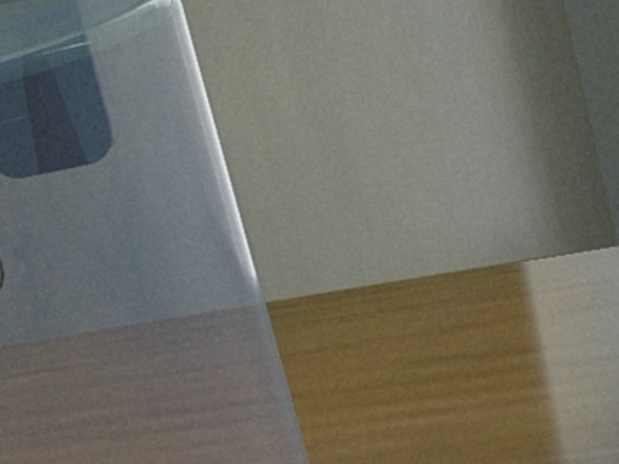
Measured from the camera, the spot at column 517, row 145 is 7 feet away.
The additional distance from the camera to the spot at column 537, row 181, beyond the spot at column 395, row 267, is 3 feet.
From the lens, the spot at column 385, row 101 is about 5 feet away.
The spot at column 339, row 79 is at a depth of 4 feet.
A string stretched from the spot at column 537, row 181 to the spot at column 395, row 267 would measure 3 feet.
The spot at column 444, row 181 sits 5 feet from the camera.
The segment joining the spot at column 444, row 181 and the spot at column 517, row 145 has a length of 2 feet.
